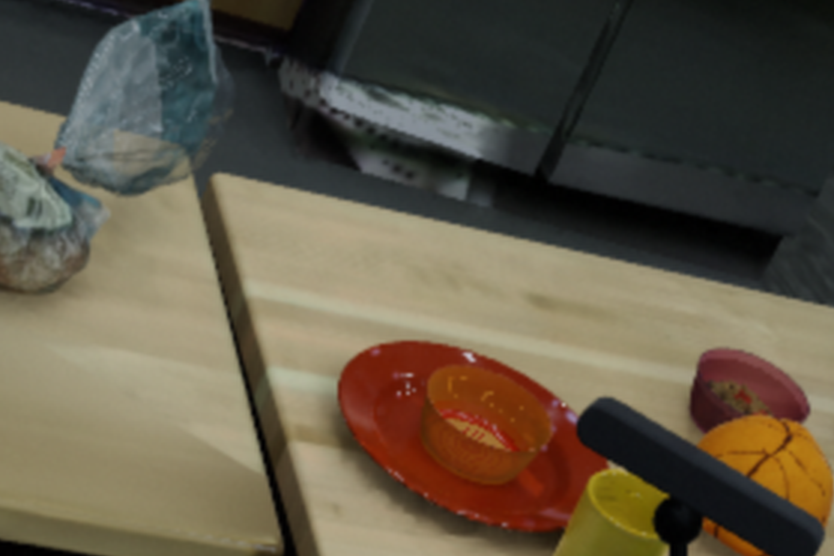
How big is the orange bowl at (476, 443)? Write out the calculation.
Real span: about 11.0 cm
Edges: (424, 397), (537, 454)
Span in the image = sqrt((537 - 424)^2 + (454 - 397)^2) = 127 px
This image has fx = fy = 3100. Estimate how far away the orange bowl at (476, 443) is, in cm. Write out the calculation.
Distance = focal length * real span / span in the image = 3100 * 11.0 / 127 = 268.5 cm
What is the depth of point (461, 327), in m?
2.918
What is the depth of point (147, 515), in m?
2.482
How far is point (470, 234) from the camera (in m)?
3.063
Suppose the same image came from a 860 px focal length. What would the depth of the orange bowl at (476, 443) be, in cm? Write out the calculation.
Distance = focal length * real span / span in the image = 860 * 11.0 / 127 = 74.5 cm
